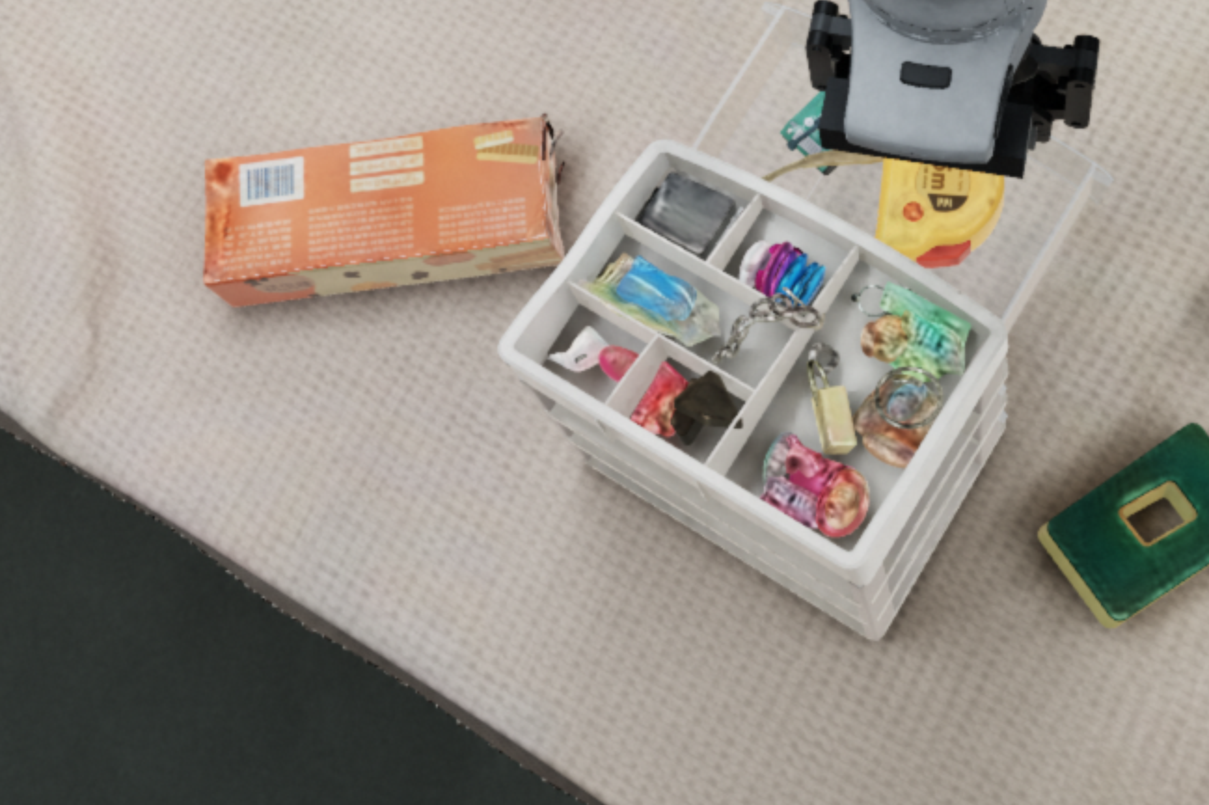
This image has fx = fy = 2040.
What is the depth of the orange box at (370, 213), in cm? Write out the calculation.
True size ~ 22.7 cm
Opposite edges: (205, 235), (556, 189)
Size in the image = sqrt((556 - 205)**2 + (235 - 189)**2) = 354 px
Depth = focal length * true size / size in the image = 2040 * 22.7 / 354 = 130.8 cm
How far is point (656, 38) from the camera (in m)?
1.353
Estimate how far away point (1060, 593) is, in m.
1.177
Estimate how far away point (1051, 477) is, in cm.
120.2
